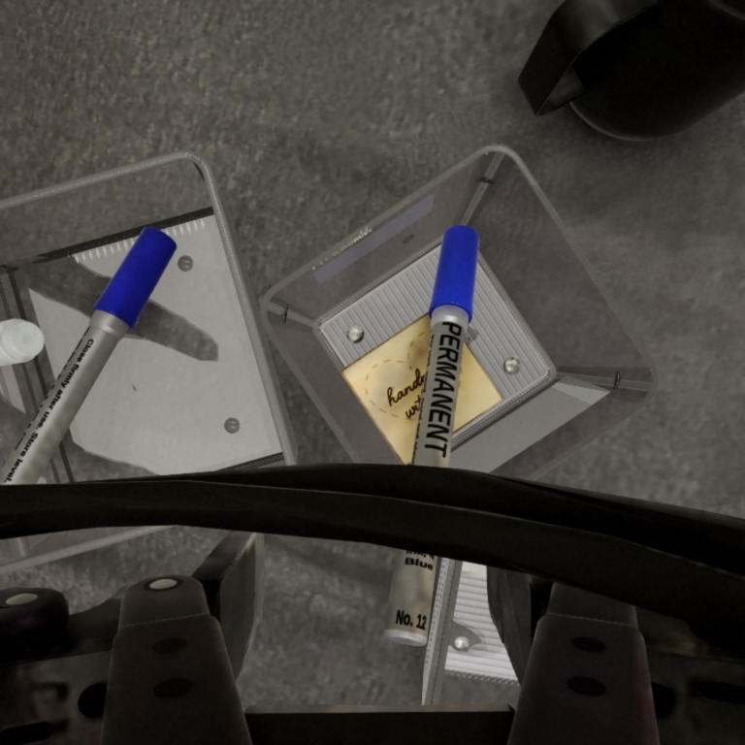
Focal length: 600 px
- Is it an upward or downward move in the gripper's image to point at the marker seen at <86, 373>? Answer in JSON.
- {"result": "up"}
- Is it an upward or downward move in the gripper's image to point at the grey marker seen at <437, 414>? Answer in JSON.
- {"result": "up"}
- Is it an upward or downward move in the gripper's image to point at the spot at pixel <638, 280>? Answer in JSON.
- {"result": "up"}
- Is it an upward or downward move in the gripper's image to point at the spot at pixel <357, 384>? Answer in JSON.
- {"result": "up"}
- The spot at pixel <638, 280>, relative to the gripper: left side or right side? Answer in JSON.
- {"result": "right"}
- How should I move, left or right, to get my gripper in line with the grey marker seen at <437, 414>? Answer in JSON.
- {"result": "right"}
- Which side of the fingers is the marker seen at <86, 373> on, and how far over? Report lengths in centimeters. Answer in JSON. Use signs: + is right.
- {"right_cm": -11.2}
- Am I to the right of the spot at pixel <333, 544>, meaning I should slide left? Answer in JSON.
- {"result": true}
